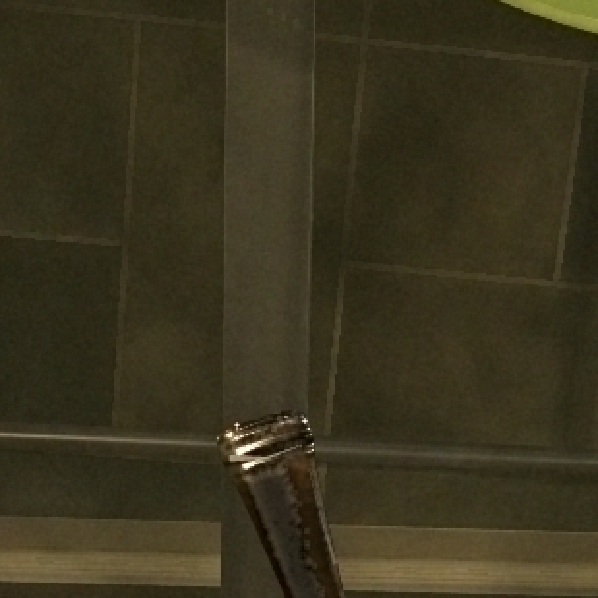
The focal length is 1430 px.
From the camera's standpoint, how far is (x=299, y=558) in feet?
0.876

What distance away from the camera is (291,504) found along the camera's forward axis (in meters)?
0.267

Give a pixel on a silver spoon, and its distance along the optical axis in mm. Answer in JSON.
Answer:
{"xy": [273, 446], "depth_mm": 265}

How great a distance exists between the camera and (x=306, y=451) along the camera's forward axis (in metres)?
0.266

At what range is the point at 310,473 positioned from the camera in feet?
0.874

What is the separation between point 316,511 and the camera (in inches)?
10.50
